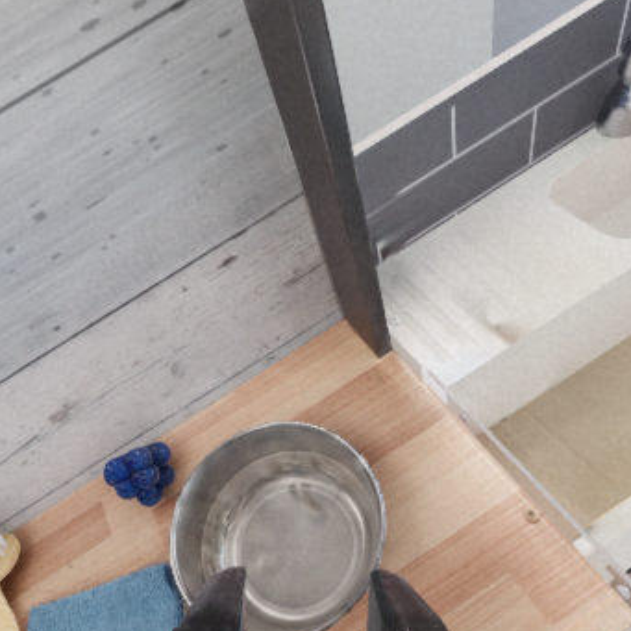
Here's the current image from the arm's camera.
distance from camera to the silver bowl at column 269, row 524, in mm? 314 mm
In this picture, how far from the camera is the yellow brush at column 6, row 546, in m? 0.330 m
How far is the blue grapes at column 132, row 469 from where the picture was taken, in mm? 321 mm
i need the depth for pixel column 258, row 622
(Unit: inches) 10.8 in
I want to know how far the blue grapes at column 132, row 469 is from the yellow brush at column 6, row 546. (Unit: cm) 11.1 cm
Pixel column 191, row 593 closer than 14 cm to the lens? No
